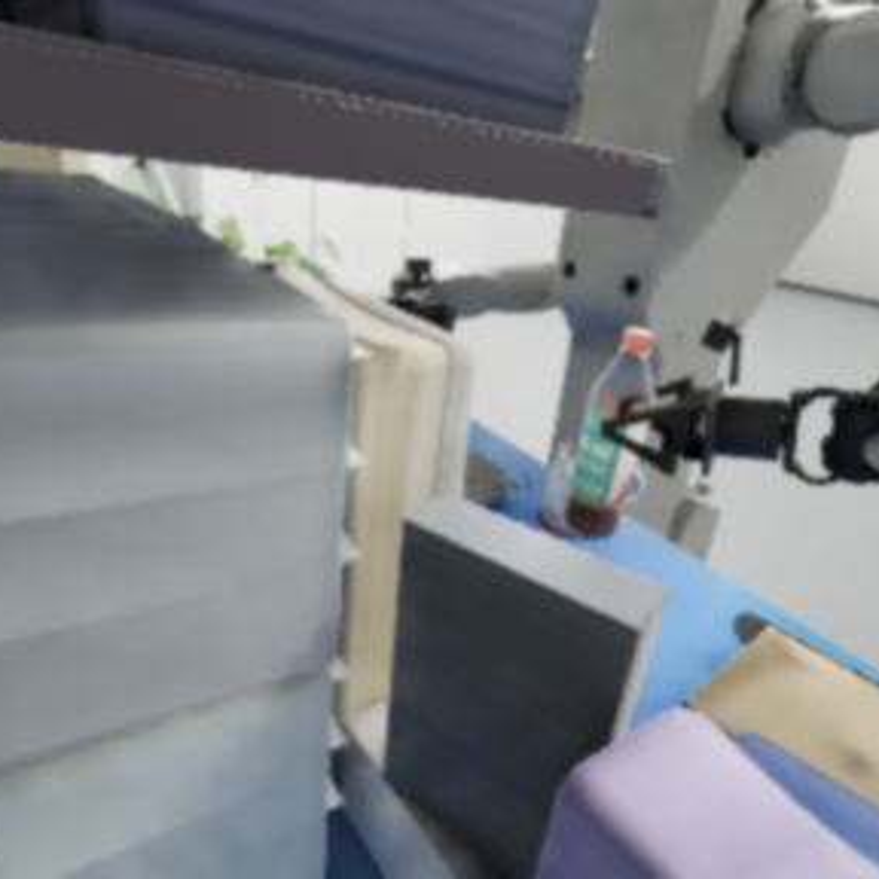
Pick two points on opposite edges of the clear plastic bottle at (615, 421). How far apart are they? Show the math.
Physical span ~ 20.6 cm
Opposite edges: (582, 539), (635, 351)
Apparent span = sqrt((635 - 582)**2 + (539 - 351)**2) = 195 px
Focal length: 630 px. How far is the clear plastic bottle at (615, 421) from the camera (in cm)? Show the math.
Distance from the camera = focal length * physical span / apparent span = 630 * 20.6 / 195 = 66.6 cm
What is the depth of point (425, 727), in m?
0.350
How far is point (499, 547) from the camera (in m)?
0.297
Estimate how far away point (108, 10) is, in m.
0.169
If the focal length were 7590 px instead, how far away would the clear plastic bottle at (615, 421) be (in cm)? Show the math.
Distance from the camera = focal length * physical span / apparent span = 7590 * 20.6 / 195 = 801.8 cm
